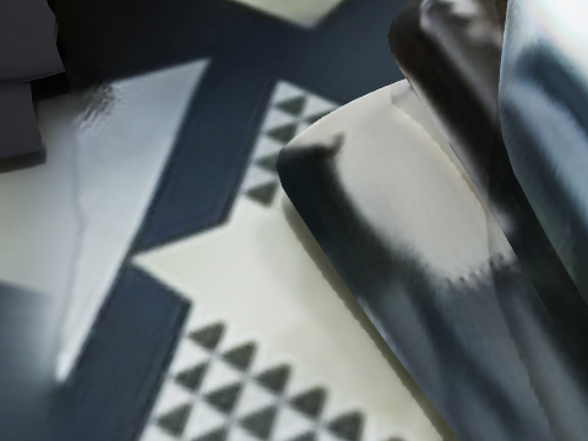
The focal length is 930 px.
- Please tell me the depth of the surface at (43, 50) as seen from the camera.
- 17.5 in
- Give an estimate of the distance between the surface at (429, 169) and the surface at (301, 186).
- 2.2 in
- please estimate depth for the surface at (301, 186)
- 14.7 in
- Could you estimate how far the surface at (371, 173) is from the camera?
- 13.9 in
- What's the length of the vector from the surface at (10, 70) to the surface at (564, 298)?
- 11.0 in
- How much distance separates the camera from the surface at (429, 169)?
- 13.5 in
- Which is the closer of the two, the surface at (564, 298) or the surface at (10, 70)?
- The surface at (564, 298)
